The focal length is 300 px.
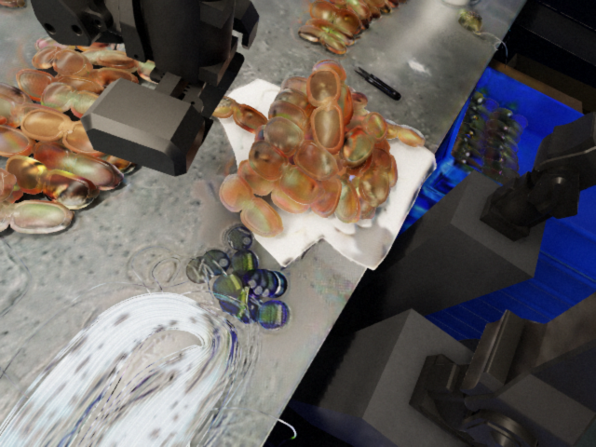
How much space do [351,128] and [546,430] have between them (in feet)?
1.15

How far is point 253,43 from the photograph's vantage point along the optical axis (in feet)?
1.86

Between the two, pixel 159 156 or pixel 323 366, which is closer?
pixel 159 156

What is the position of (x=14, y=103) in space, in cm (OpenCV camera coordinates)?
(-34.7, -14.7, 36.4)

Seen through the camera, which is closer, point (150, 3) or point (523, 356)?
point (150, 3)

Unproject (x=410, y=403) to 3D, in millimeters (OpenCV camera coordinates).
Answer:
(121, 194, 320)

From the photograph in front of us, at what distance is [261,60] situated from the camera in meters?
0.55

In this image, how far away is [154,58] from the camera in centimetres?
20.1

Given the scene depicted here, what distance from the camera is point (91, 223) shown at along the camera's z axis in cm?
34.7

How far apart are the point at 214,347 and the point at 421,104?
557mm

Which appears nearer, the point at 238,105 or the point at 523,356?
the point at 523,356

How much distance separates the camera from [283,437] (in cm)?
89.4

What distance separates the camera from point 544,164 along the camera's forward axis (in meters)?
0.36

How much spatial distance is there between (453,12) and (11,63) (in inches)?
38.22

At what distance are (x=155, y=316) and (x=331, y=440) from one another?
0.87 meters

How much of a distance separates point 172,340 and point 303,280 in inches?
6.12

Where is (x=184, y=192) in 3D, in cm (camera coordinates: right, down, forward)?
(-14.8, -4.1, 38.9)

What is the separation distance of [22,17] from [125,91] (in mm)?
524

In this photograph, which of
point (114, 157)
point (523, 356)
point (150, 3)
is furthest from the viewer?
point (114, 157)

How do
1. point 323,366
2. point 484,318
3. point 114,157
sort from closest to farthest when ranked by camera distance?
point 114,157 → point 323,366 → point 484,318

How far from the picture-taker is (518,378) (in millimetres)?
188

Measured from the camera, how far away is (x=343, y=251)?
39.1cm

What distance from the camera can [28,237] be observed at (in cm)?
32.6
